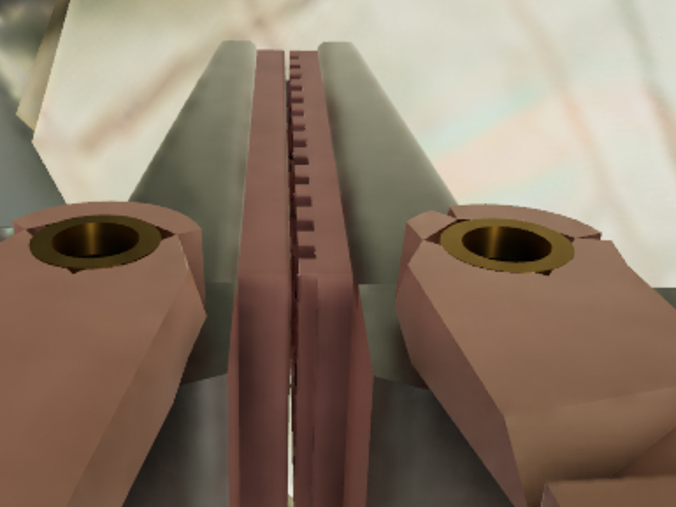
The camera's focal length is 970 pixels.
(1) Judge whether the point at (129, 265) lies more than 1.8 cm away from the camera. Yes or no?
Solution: Yes
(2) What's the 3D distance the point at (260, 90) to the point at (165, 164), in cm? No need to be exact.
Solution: About 2 cm
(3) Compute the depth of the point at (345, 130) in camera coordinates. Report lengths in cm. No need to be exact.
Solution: About 8 cm
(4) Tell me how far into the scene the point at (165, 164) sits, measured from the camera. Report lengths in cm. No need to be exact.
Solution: About 7 cm
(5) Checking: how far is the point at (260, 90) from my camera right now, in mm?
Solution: About 90 mm
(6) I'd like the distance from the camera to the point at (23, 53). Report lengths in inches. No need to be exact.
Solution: About 7 in
